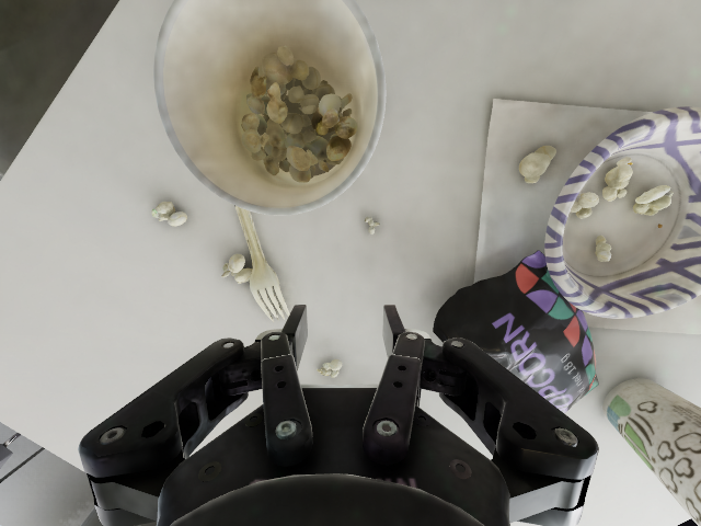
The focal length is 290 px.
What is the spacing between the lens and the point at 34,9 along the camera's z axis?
462mm

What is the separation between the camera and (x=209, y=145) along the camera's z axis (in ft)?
0.448

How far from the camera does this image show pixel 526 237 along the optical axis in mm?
242

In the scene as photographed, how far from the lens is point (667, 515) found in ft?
1.134

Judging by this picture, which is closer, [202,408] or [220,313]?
[202,408]

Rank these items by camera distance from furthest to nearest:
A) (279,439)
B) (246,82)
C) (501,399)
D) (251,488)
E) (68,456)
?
1. (68,456)
2. (246,82)
3. (501,399)
4. (279,439)
5. (251,488)

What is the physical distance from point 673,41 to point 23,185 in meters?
0.499

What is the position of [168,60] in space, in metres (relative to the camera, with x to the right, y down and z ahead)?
(-0.070, -0.077, 0.110)

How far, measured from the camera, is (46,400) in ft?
0.958

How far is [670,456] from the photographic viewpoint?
0.746 ft

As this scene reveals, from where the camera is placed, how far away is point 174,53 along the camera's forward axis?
11.1 cm

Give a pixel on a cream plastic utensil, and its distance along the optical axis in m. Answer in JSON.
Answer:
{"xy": [261, 273], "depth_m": 0.241}

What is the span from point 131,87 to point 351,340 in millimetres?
265

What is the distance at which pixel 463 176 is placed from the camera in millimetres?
230

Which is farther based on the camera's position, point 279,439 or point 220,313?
point 220,313

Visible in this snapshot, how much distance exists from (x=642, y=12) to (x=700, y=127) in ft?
0.292

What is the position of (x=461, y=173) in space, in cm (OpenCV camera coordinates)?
(8.8, -7.1, 22.9)

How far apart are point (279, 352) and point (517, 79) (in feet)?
0.805
